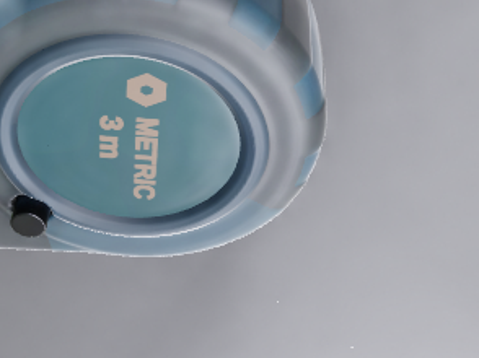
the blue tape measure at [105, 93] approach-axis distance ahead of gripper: 2.9 centimetres
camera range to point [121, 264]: 21.3 centimetres
